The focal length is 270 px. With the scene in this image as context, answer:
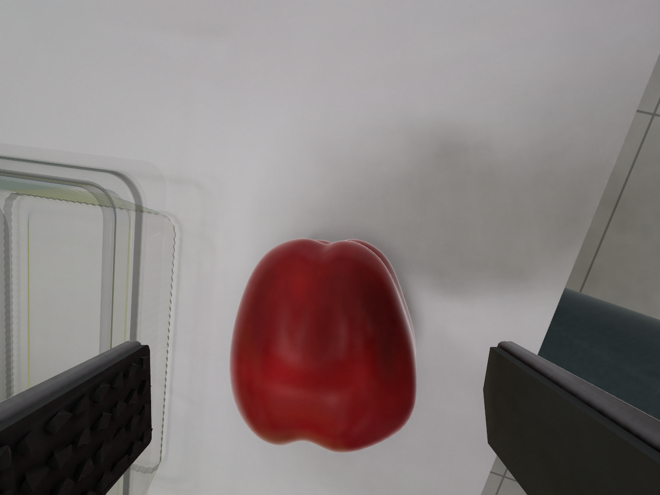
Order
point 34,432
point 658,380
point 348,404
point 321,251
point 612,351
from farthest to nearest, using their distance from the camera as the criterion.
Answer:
1. point 612,351
2. point 658,380
3. point 321,251
4. point 348,404
5. point 34,432

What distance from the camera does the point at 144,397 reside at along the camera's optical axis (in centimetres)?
6.5

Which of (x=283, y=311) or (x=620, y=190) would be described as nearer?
(x=283, y=311)

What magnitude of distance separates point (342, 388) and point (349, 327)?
19 mm

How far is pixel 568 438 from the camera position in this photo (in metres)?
0.044

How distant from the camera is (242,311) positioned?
103 mm

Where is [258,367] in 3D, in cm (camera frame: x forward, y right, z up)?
(9.0, -2.4, -4.0)

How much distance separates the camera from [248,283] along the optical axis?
109mm

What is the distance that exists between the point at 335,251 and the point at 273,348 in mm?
41

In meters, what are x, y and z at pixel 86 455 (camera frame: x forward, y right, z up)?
(0.049, -0.045, -0.038)

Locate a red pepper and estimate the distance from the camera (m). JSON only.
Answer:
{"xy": [320, 344], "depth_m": 0.089}

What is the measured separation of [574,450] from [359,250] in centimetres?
7.5

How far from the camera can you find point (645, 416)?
38 millimetres

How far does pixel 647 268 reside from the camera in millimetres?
793

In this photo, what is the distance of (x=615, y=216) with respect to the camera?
0.789 m

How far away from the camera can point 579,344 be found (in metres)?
0.234

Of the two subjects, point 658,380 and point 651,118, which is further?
point 651,118

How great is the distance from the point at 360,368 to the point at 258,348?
3.5cm
